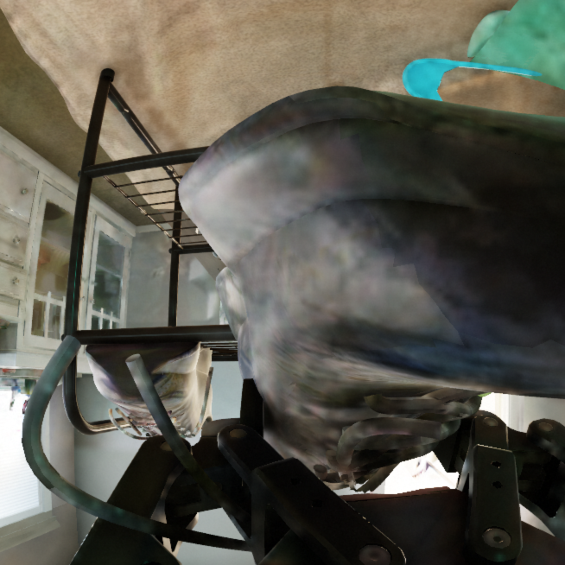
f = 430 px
[request] Teleop check: in the wrist view, should I jog up or down to line up with the blue plastic clothes hanger located at (424, 79), and how far, in centimeters?
[reply] up: 20.4
[request] how far r the fingers from the black metal rack located at (189, 333)
Measure in centimeters. Number only.
[reply] 21.7
[request] Is the blue plastic clothes hanger located at (424, 79) beyond where the jaws end up after a 10 centimetres advance along their pointing direction?
[reply] Yes.
